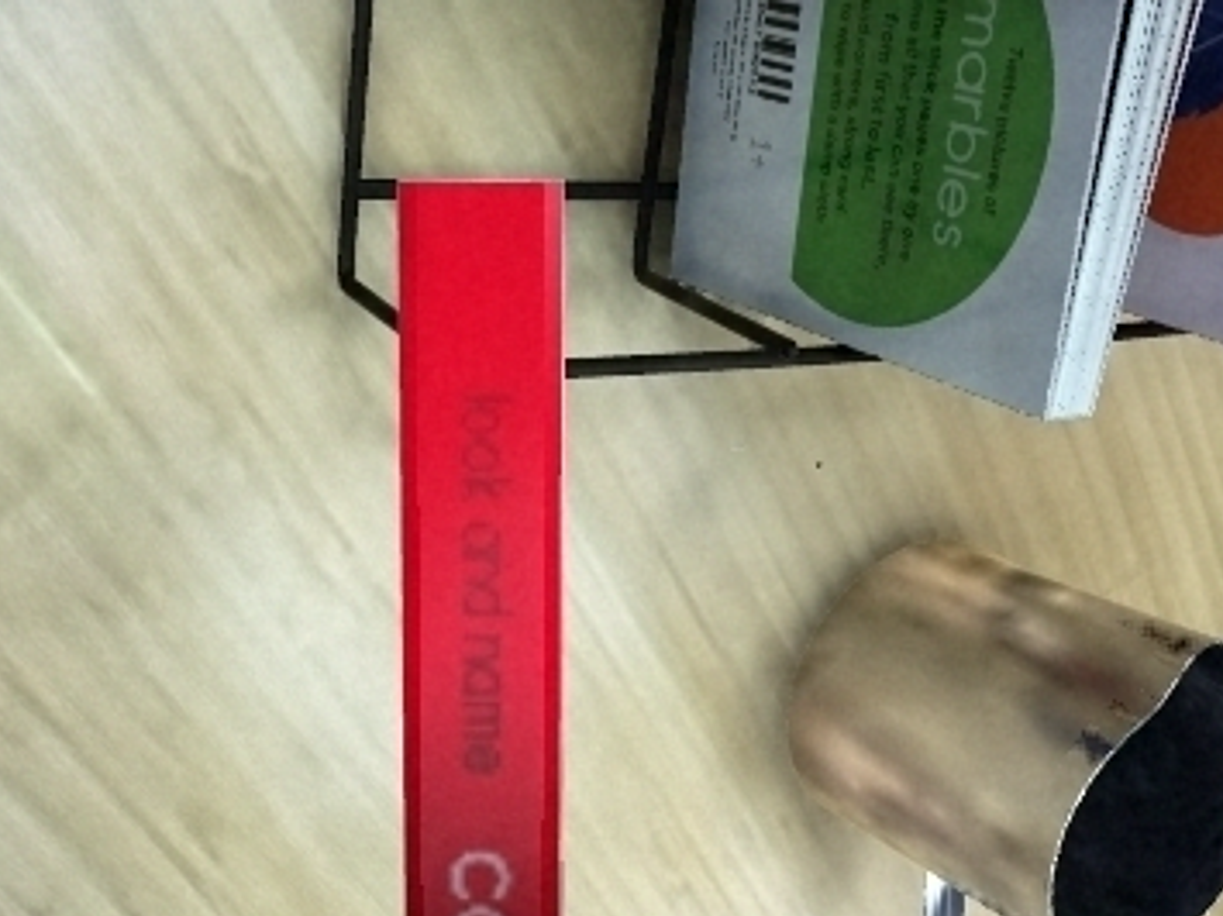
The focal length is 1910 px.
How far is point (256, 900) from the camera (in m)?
0.40
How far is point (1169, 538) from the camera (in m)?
0.51
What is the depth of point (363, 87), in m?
0.34
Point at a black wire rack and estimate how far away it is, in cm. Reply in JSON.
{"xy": [783, 349], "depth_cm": 34.7}
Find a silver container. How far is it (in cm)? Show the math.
Location: (1007, 769)
Edges: (844, 593), (1203, 915)
Apparent span = sqrt((1203 - 844)^2 + (915 - 593)^2) = 482 px
Real span: about 10.9 cm
Depth = focal length * real span / apparent span = 1910 * 10.9 / 482 = 43.2 cm
